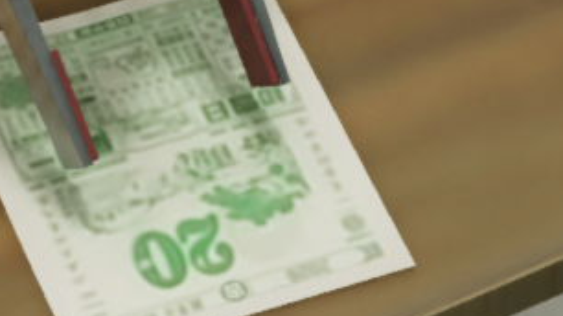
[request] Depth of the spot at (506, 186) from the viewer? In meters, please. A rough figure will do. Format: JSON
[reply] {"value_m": 1.7}
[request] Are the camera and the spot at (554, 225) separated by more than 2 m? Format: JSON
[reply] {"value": false}
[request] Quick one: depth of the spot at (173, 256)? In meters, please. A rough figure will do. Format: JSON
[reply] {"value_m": 1.7}
